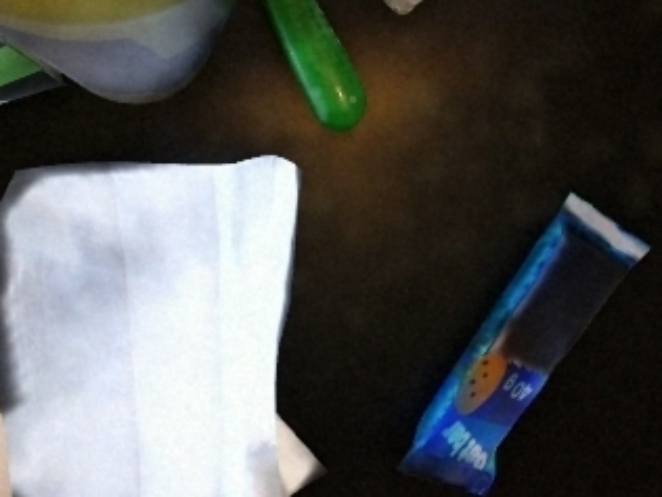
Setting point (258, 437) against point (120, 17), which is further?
point (258, 437)

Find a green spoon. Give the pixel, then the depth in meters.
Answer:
(298, 9), 0.179 meters

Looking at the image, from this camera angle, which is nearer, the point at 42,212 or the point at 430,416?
the point at 42,212

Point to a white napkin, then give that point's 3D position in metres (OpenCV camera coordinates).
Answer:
(107,254), at (-0.082, 0.003, 0.171)

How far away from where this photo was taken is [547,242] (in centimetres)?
23.4

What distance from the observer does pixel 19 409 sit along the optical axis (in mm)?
165

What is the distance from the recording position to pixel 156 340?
0.18 metres

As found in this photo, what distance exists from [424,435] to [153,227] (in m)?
0.15

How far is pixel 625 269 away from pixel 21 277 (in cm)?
25.1

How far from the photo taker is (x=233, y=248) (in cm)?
15.4

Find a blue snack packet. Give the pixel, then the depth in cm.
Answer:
[499, 347], 23.2 cm

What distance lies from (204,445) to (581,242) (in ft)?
0.60

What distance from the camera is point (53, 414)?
17.1 cm

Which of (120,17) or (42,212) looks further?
(42,212)

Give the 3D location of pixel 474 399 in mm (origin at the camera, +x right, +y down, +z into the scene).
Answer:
(60, 68, 232)

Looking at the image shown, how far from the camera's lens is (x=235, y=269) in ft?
0.51

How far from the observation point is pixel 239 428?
0.16 meters

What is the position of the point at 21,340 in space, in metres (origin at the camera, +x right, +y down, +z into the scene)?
(-0.107, 0.032, 0.158)

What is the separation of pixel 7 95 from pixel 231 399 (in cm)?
12.3

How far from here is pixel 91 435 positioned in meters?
0.18
